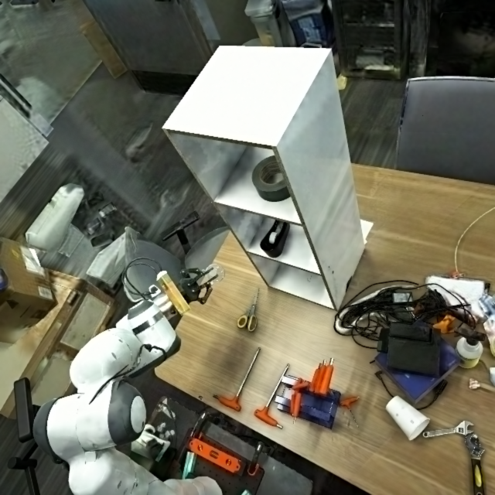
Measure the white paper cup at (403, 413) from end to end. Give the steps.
Actual size ≈ 13.2 cm
Edges: (390, 400), (421, 431)
Apparent size = √((421 - 390)² + (431 - 400)²) = 44 px
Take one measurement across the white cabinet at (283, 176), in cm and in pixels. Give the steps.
Actual size ≈ 42.9 cm
Edges: (207, 195), (350, 161)
Apparent size = √((350 - 207)² + (195 - 161)²) = 147 px
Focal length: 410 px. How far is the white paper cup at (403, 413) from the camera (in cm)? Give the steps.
Depth = focal length · actual size / apparent size = 410 · 13.2 / 44 = 123.0 cm
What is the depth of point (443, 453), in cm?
123.5
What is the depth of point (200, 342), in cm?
168.2
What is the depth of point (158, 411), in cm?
151.1
